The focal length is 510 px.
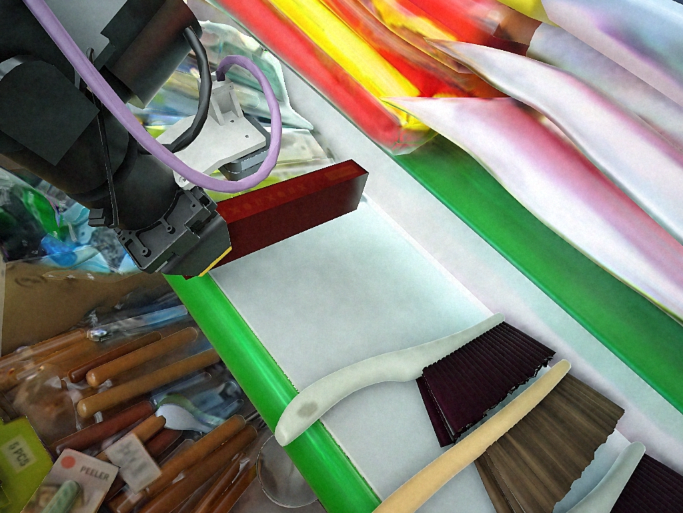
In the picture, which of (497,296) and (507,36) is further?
(497,296)

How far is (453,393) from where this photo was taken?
1.493 feet

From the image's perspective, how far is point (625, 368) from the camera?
1.755 ft

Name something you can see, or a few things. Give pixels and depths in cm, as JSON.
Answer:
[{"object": "white spoon", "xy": [179, 415], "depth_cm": 68.9}, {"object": "long red box", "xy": [257, 222], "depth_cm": 45.7}, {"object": "yellow wooden brush", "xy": [551, 437], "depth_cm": 45.1}, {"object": "pale green brush", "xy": [467, 389], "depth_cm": 46.5}]

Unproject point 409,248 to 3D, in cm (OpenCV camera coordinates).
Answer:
(8.8, -1.0, 66.5)

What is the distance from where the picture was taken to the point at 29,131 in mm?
225

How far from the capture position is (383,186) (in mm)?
709

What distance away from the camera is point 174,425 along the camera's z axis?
682 mm

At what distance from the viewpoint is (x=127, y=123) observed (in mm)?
220

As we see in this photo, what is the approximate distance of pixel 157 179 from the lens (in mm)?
337

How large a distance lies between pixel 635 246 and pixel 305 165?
0.56 metres

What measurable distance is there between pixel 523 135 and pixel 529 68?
0.02 metres

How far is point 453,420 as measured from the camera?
42.8 centimetres

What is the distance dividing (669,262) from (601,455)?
1.443ft

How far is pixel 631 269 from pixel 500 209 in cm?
10.9

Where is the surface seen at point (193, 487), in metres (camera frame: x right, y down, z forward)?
(-0.185, 0.287, 0.640)

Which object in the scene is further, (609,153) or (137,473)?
(137,473)
